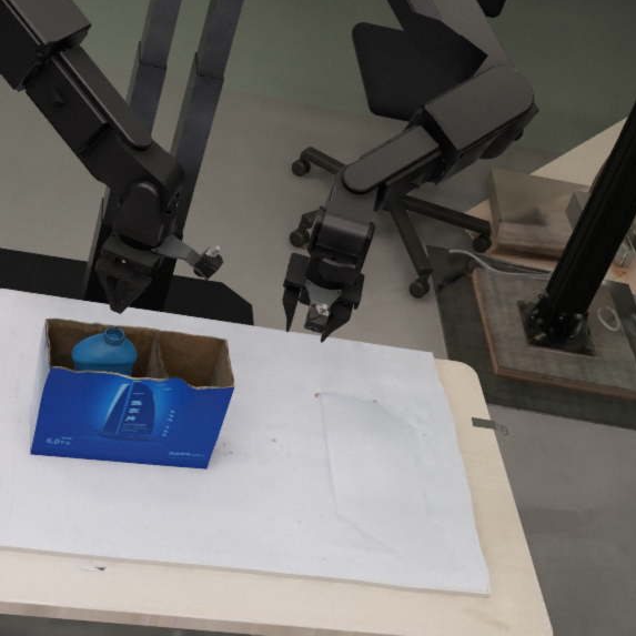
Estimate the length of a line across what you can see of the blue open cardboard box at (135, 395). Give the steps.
Real size ≈ 25.8 cm
Edge pixels: (33, 385), (228, 405)
Size in pixels = sqrt((228 - 33)^2 + (405 - 385)^2) = 196 px
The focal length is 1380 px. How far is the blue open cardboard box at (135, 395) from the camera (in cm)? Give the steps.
Distance = focal length * real size / size in pixels = 1380 * 25.8 / 196 = 181.7 cm
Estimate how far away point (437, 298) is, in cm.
355.8
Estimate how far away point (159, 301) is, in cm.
250.9
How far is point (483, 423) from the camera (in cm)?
219.0
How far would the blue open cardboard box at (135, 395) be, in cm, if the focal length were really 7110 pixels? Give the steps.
Distance = focal length * real size / size in pixels = 7110 * 25.8 / 196 = 935.9 cm
